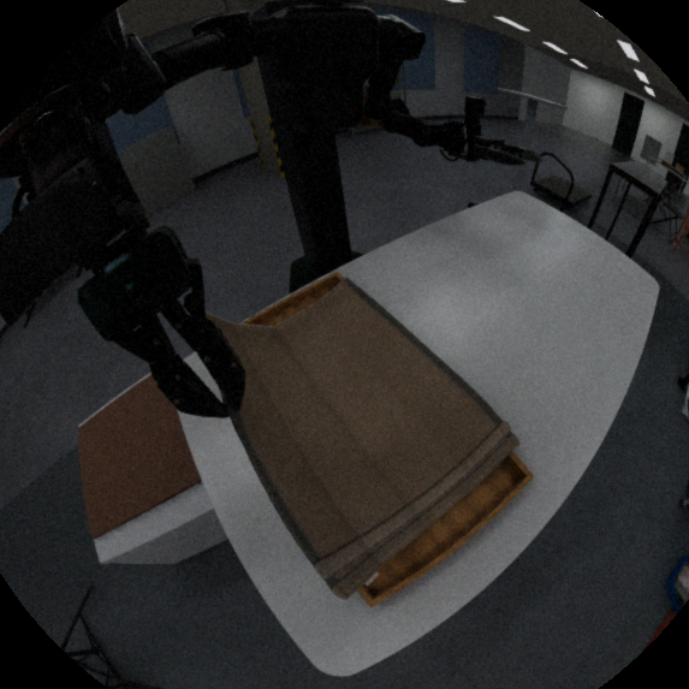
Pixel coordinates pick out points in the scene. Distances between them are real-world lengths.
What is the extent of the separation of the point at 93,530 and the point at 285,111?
144.1cm

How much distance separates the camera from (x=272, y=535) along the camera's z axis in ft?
1.026

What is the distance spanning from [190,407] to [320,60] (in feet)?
2.345

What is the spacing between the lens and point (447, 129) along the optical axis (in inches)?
22.10

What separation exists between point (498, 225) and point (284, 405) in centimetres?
70.4

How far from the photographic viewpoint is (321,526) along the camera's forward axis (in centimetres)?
23.2

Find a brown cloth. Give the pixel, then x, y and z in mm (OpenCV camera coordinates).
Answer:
(409, 432), at (87, 117, 365)

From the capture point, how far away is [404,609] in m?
0.236

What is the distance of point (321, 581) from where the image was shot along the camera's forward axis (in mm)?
271

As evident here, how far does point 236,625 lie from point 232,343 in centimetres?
121.3

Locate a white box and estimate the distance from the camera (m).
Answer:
[179,523], 0.607 m

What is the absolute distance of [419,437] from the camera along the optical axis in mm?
359

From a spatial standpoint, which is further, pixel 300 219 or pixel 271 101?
pixel 300 219

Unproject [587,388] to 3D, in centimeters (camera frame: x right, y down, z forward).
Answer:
(41.3, 7.4, 36.2)

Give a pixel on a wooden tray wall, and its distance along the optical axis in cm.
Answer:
[487,518], 27.0 cm

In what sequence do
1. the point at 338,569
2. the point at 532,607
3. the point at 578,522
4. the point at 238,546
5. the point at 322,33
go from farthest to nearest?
1. the point at 578,522
2. the point at 532,607
3. the point at 322,33
4. the point at 238,546
5. the point at 338,569

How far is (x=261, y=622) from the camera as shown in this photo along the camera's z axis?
0.720m

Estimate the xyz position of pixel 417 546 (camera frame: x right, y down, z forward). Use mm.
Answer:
(87, 243, 279)

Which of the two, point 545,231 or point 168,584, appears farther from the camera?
point 168,584

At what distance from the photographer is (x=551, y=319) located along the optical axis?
45.7cm
